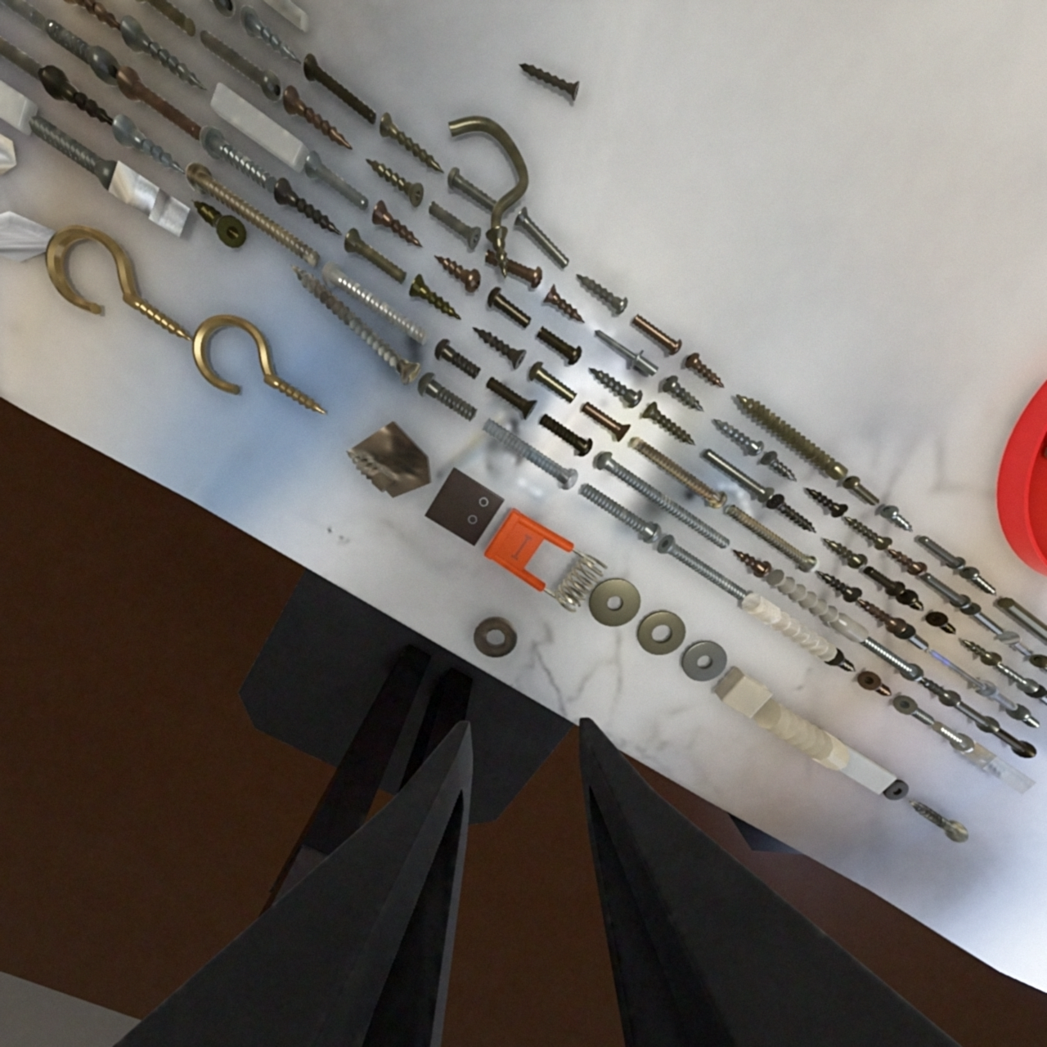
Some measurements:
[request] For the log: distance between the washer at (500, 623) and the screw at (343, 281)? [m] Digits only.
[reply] 0.131
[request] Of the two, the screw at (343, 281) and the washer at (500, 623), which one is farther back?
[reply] washer
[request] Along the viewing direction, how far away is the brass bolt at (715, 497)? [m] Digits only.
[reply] 0.133
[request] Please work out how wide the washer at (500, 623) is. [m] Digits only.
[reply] 0.018
